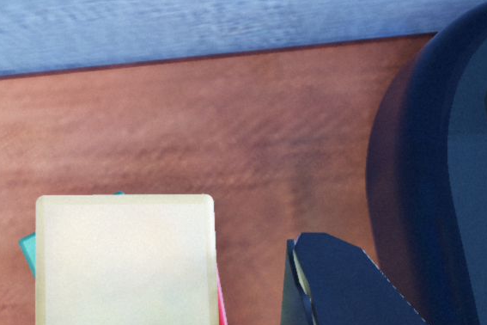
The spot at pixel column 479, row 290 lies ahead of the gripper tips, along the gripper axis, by 2.2 in.
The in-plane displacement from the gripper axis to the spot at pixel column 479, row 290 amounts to 3.4 in right and 1.6 in down.
